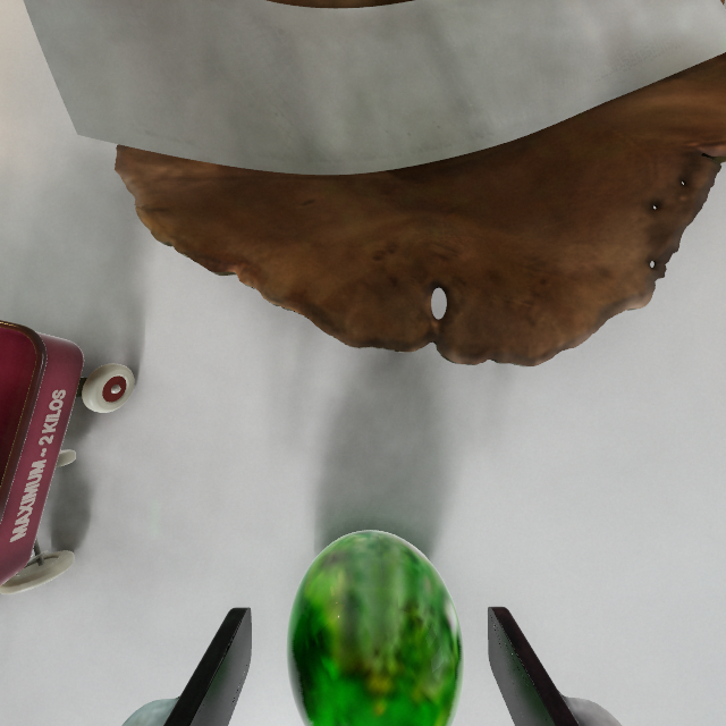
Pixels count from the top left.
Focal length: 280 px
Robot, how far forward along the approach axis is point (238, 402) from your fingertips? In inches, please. 0.8 inches
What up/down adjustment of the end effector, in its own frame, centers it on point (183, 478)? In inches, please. up 1.7 inches
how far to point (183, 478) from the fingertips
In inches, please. 3.9 inches
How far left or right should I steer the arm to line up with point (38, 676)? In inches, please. left 6.0 inches
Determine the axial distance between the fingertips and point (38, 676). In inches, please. 0.7 inches
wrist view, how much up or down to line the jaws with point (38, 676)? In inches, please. down 1.9 inches
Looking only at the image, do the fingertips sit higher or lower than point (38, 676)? higher
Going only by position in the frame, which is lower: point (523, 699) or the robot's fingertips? point (523, 699)
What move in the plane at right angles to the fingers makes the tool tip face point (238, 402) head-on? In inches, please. left 2.4 inches and up 3.1 inches
